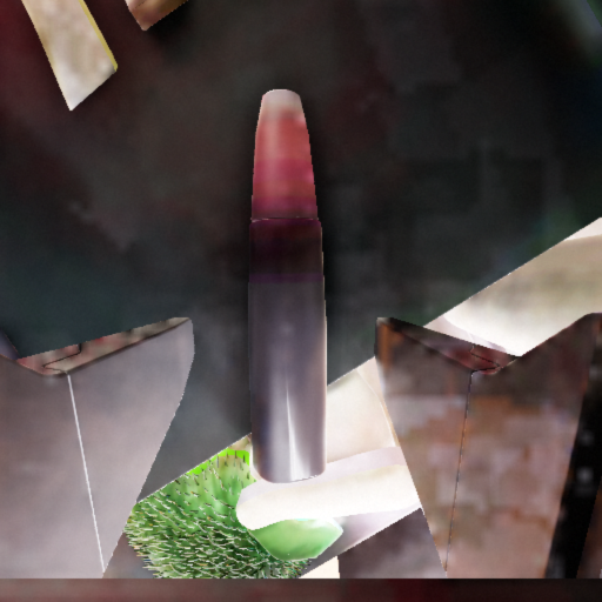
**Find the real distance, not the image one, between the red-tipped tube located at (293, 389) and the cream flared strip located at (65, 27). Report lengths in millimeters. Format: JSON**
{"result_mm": 117}

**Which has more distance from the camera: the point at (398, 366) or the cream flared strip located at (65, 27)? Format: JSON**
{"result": "cream flared strip located at (65, 27)"}

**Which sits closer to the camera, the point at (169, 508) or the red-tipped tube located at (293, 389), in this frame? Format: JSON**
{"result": "red-tipped tube located at (293, 389)"}

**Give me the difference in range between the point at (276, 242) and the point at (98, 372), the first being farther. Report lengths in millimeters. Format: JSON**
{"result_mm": 46}

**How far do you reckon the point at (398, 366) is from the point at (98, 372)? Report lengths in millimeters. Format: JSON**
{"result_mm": 58}

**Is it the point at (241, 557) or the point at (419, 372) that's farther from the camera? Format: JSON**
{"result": "point at (241, 557)"}

